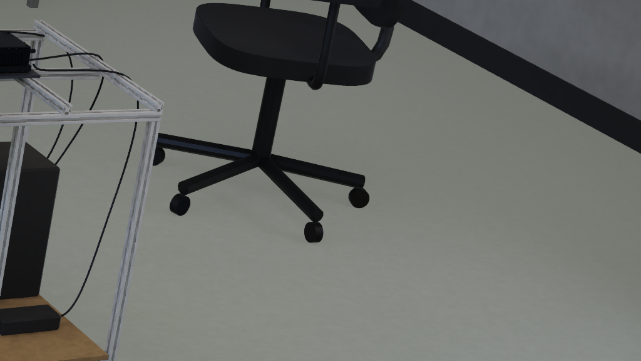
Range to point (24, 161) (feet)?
14.6 feet
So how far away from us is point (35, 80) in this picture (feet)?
13.7 feet
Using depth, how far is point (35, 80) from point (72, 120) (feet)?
0.4 feet
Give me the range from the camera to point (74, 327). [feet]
14.6 feet
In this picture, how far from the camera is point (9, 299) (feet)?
14.9 feet
